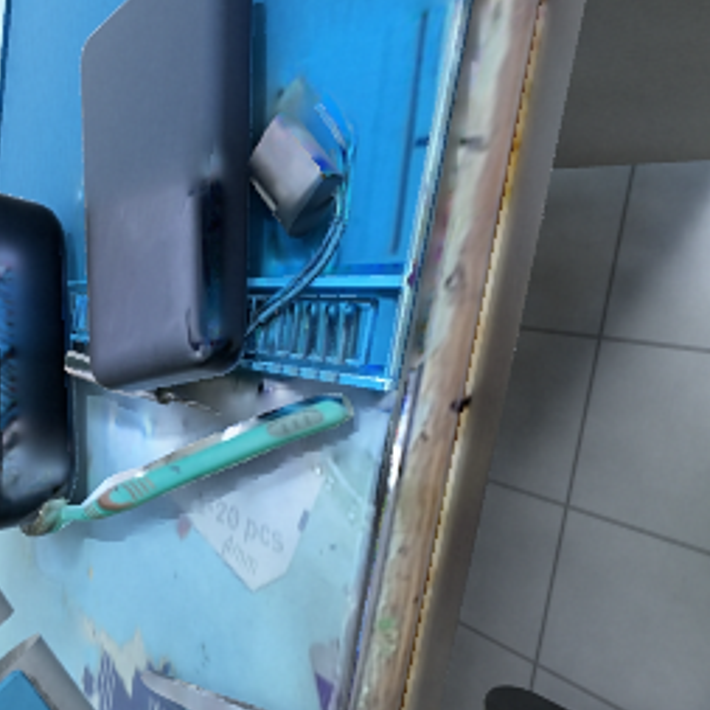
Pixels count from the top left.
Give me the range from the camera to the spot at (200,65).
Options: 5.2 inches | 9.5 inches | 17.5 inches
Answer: 5.2 inches
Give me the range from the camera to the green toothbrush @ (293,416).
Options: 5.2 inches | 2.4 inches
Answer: 5.2 inches
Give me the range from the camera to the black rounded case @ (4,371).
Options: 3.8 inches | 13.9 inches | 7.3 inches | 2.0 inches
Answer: 7.3 inches
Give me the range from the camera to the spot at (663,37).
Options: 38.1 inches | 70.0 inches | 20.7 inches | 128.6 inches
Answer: 20.7 inches
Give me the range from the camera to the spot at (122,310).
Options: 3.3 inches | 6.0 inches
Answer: 6.0 inches
